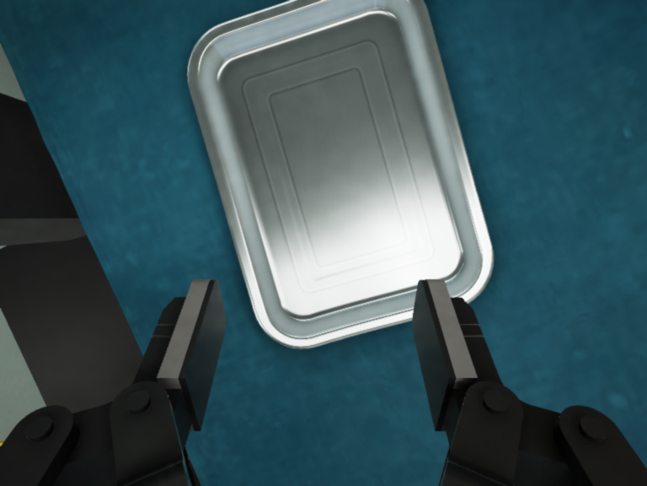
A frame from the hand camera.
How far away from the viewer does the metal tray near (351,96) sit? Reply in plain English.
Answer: Estimated at 357 mm.
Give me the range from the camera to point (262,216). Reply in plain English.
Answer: Its depth is about 367 mm.
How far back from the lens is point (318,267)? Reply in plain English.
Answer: I'd estimate 367 mm.
